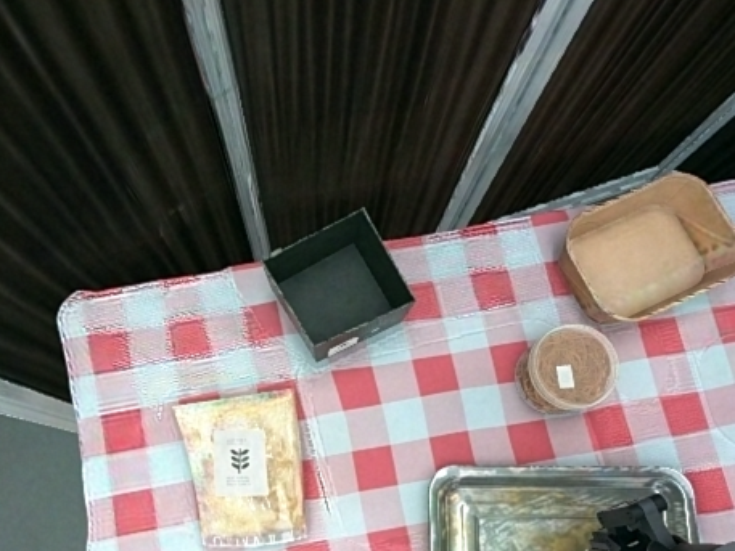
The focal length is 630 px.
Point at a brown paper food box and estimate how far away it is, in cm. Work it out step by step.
Position in the image: (689, 233)
Edges: (569, 286), (726, 213)
Size in the image = sqrt((726 - 569)^2 + (286 - 213)^2) = 173 px
Actual size: about 16.9 cm
Distance from the camera = focal length * actual size / size in the image = 630 * 16.9 / 173 = 61.5 cm
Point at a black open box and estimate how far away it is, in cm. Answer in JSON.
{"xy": [364, 283], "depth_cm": 67.6}
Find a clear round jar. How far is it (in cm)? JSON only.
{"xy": [531, 400], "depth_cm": 63.2}
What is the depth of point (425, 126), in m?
0.90
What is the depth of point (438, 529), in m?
0.61
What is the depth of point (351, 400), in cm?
65.2
